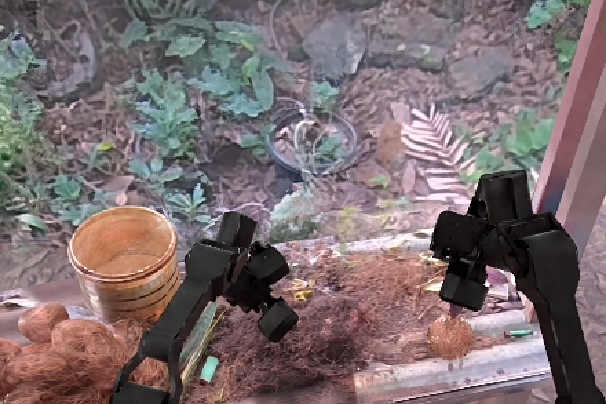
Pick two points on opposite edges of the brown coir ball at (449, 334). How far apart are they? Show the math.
True span ≈ 8.2 cm
Edges: (441, 317), (460, 358)
Span in the image = √((460 - 441)² + (358 - 317)²) = 45 px
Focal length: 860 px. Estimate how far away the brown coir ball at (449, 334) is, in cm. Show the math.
Depth = focal length · true span / span in the image = 860 · 8.2 / 45 = 156.7 cm
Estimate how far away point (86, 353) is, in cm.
135.8
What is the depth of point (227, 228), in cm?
135.1
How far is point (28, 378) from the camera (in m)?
1.354
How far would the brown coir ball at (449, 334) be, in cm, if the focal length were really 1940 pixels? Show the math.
Depth = focal length · true span / span in the image = 1940 · 8.2 / 45 = 353.5 cm
